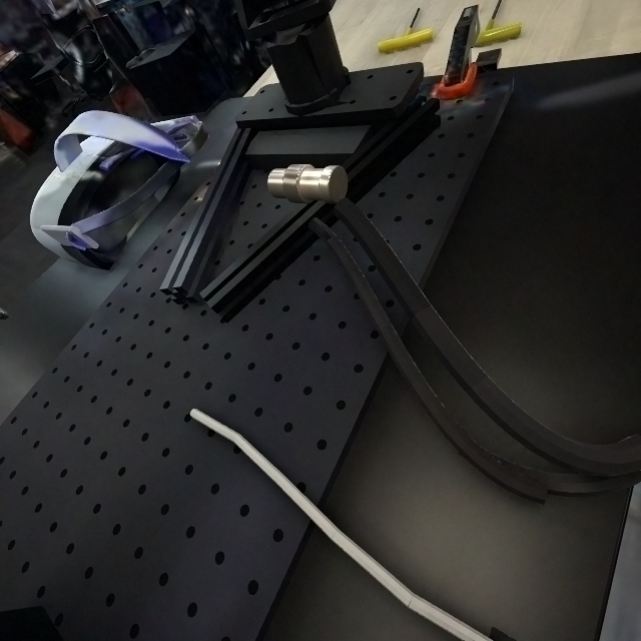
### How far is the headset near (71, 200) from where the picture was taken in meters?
0.375

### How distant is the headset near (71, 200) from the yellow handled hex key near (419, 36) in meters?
0.508

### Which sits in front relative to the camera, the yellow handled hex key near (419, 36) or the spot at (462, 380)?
spot at (462, 380)

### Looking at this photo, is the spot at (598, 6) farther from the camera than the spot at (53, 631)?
yes

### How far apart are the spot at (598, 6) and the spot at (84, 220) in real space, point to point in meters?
0.612

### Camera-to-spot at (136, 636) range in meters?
0.183

